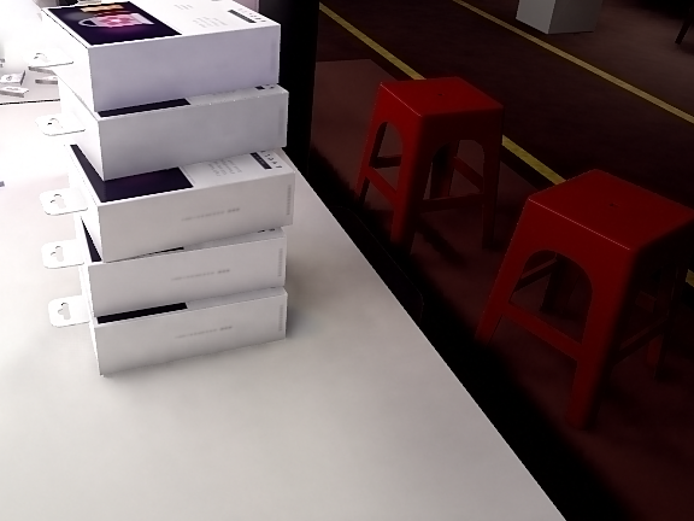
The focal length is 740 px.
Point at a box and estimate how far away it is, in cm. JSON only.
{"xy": [183, 208], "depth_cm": 57.2}
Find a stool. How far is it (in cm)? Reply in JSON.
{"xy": [440, 128], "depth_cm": 204.0}
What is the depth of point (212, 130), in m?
0.597
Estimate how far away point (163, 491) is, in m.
0.511
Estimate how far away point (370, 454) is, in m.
0.548
